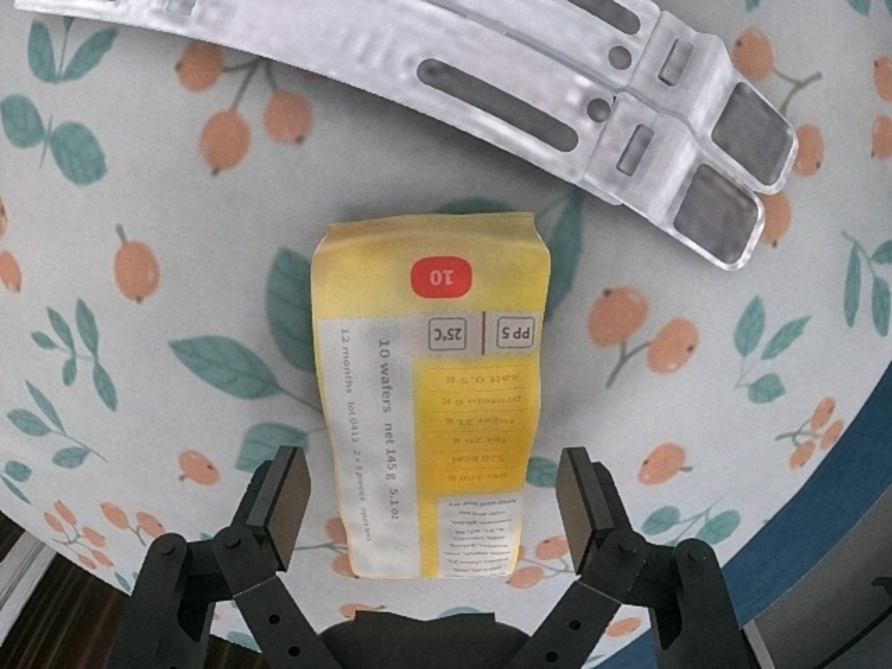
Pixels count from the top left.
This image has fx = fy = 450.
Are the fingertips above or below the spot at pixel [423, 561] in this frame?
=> Above
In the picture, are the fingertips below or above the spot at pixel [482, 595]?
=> Above
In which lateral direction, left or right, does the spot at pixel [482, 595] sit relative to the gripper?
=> Right
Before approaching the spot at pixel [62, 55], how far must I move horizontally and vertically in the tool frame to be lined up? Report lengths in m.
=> Left 0.14 m, then up 0.15 m
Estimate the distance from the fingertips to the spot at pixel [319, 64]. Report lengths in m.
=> 0.13 m
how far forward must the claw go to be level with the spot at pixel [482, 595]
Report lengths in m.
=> 0.02 m
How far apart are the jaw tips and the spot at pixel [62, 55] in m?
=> 0.21 m
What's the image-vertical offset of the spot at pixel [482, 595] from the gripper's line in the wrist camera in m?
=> Down 0.13 m
